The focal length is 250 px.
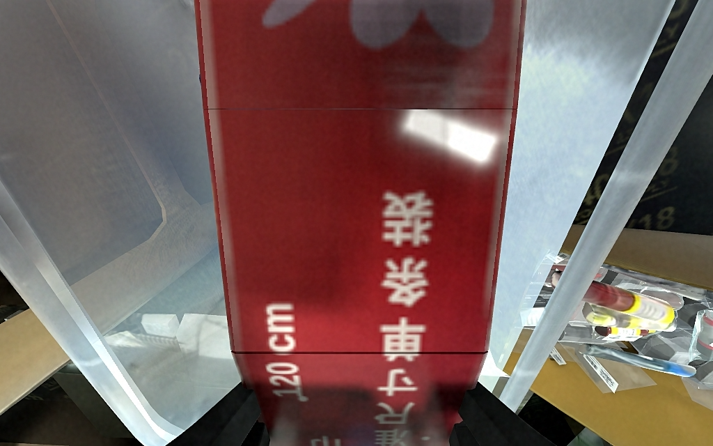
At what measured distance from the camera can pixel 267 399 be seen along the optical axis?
0.066 meters

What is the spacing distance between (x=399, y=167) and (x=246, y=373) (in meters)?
0.061

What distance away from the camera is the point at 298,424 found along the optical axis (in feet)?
0.235

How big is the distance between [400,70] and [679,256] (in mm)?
487

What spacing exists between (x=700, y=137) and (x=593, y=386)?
1.170 feet

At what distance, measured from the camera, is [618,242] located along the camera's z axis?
1.092ft

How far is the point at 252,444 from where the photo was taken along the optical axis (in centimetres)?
6.8

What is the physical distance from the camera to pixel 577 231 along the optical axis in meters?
0.355

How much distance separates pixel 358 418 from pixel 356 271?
1.89 inches

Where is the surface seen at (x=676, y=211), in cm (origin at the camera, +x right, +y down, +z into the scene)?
(46.8, -1.7, 36.2)

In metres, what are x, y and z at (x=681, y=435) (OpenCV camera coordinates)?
(0.400, 0.262, 0.305)

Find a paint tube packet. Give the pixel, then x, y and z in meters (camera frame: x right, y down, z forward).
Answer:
(629, 307), at (0.346, 0.107, 0.314)

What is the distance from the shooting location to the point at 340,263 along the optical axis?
53 mm

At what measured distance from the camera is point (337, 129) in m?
0.048

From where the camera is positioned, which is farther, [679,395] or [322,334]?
[679,395]

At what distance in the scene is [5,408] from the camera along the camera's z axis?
145mm

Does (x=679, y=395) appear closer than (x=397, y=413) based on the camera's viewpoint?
No
